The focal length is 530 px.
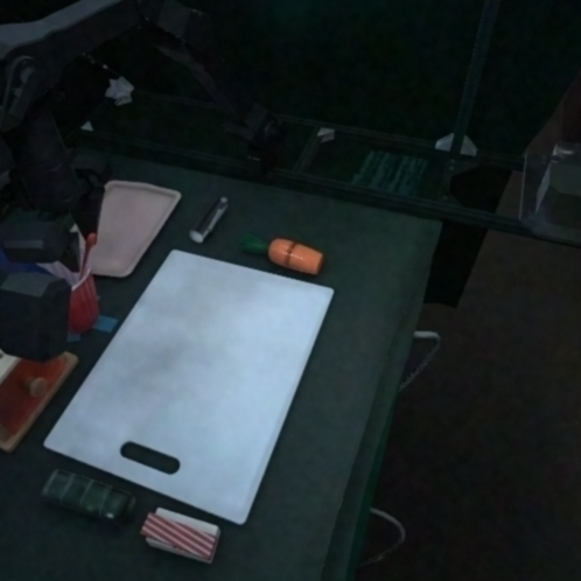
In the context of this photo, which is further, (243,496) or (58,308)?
(243,496)

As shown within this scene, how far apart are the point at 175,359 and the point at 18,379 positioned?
0.202 metres

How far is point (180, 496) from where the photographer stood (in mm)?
633

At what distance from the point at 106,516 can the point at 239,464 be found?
0.524 ft

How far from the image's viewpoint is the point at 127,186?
0.992 meters

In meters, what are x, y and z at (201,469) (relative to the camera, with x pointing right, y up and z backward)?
(-0.109, -0.217, -0.653)

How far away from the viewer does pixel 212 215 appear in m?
0.912

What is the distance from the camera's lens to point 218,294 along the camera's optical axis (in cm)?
82.6

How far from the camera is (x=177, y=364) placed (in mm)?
747

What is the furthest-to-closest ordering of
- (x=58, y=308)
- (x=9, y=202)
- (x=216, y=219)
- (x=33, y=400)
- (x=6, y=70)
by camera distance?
(x=216, y=219), (x=33, y=400), (x=9, y=202), (x=6, y=70), (x=58, y=308)

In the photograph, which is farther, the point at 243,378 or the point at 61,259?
the point at 243,378

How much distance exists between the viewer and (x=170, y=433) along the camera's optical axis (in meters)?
0.682

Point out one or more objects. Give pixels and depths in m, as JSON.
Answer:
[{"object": "orange toy carrot", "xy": [307, 263], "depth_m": 0.833}, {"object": "white cutting board", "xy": [219, 335], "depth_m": 0.777}, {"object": "dark green block", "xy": [82, 489], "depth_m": 0.613}]

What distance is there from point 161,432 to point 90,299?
0.218 meters

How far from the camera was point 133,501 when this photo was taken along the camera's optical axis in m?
0.624

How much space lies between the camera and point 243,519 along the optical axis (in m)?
0.616

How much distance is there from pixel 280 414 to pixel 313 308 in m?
0.179

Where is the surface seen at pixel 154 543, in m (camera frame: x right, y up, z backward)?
(-0.148, -0.275, -0.585)
